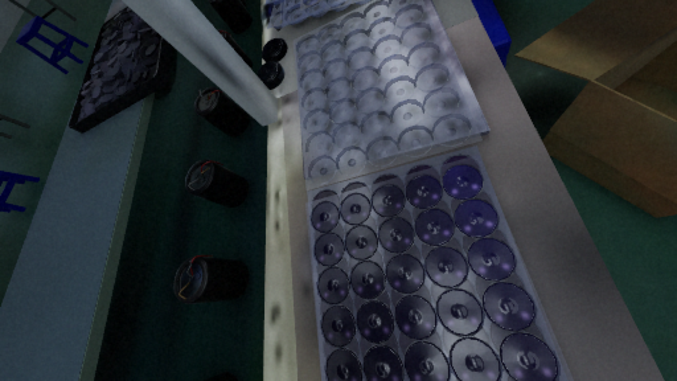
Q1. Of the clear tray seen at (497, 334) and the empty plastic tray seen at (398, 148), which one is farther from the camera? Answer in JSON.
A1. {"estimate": "empty plastic tray"}

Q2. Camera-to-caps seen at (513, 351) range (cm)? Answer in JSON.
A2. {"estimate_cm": 23.5}

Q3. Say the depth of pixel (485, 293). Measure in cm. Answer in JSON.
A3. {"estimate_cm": 25.7}

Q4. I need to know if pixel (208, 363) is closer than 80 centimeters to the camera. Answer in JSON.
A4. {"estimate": true}

